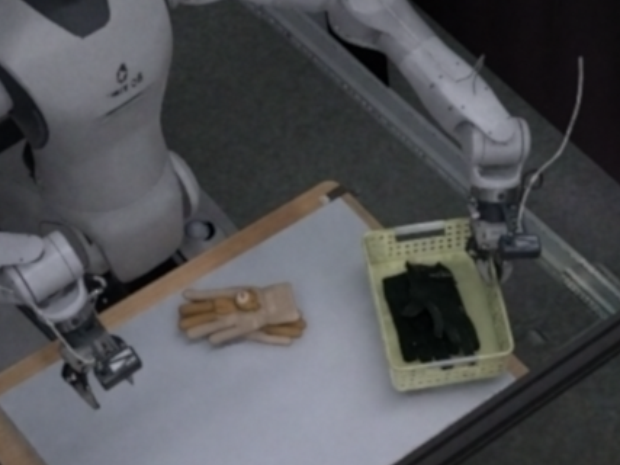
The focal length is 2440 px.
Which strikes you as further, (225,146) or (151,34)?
(225,146)

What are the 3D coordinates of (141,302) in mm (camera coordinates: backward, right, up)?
(-4173, -288, -120)

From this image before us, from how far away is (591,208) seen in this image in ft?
16.675

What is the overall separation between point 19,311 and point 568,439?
1097mm

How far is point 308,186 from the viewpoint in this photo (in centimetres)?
511.4

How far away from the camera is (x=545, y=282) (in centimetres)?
496.1

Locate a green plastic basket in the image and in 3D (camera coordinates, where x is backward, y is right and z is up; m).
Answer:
(485, 300), at (-4.102, 0.296, -0.114)

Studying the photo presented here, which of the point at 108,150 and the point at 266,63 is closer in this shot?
the point at 108,150

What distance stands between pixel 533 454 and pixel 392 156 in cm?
79.2

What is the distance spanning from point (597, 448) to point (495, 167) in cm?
72.4

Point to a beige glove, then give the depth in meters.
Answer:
(253, 311), 4.085 meters

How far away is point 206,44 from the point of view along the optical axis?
5.365 meters

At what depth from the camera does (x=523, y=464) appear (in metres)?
4.688

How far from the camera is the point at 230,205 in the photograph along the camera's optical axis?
5.081 metres

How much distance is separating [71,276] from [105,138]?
17.04 inches

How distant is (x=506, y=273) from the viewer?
403.0 centimetres

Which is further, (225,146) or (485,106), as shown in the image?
(225,146)

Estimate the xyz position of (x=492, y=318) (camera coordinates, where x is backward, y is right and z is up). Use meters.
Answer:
(-4.067, 0.305, -0.144)

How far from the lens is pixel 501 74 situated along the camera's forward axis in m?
5.037
